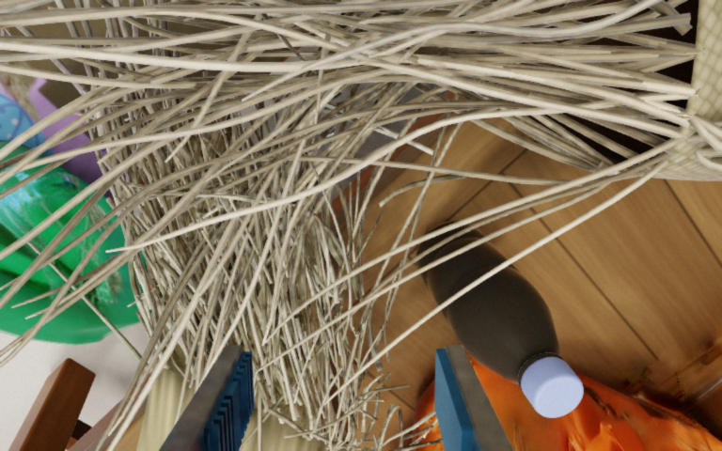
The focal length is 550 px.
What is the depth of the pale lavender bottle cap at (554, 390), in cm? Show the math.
True span ≈ 3.6 cm
Opposite edges: (533, 362), (570, 411)
Span in pixels = √((570 - 533)² + (411 - 362)²) = 61 px
Depth = focal length · true span / span in pixels = 550 · 3.6 / 61 = 32.5 cm
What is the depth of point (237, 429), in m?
0.157
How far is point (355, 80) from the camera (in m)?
0.317
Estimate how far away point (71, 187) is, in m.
0.549
